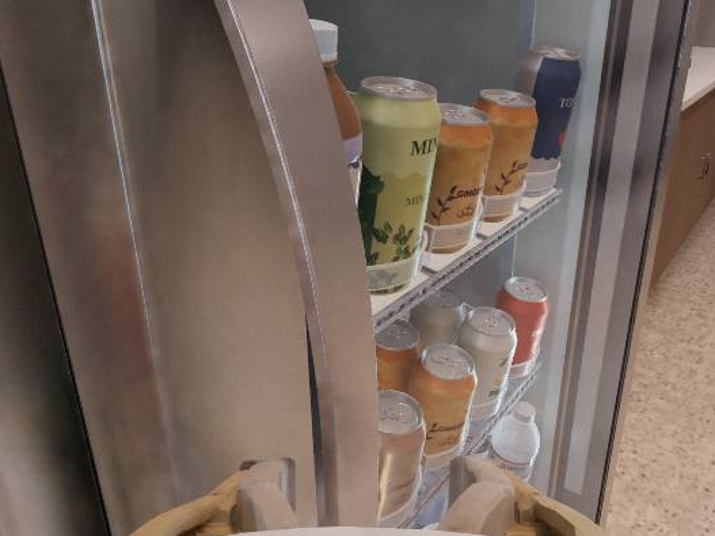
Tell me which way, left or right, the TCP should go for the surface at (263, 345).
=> I'd say left.
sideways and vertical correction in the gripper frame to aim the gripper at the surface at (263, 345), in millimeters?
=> Move the gripper 36 millimeters to the left and 44 millimeters up.
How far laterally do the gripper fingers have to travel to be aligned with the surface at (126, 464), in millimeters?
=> My estimate is 80 millimeters to the left.
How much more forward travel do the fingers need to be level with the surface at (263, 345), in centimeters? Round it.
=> Looks like 1 centimeter.
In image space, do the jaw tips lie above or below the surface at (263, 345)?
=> In the frame, the jaw tips are below the surface at (263, 345).
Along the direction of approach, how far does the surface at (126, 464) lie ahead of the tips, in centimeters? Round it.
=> 1 centimeter ahead.
